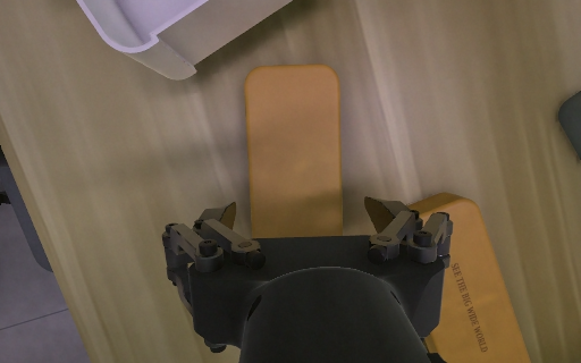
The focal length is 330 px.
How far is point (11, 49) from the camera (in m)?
0.25
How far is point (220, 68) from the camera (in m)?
0.26
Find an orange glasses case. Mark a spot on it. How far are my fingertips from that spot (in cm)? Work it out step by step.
Where the fingertips would meet: at (300, 201), depth ~ 23.5 cm
Orange glasses case: at (277, 112), depth ~ 22.9 cm
Forward = object depth - fingertip depth = 22.9 - 23.5 = -0.6 cm
Right of the fingertips ~ -1.6 cm
Down from the fingertips ~ -6.1 cm
Distance = sqrt(forward**2 + right**2 + down**2) = sqrt((-0.6)**2 + (-1.6)**2 + (-6.1)**2) = 6.3 cm
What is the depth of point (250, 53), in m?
0.26
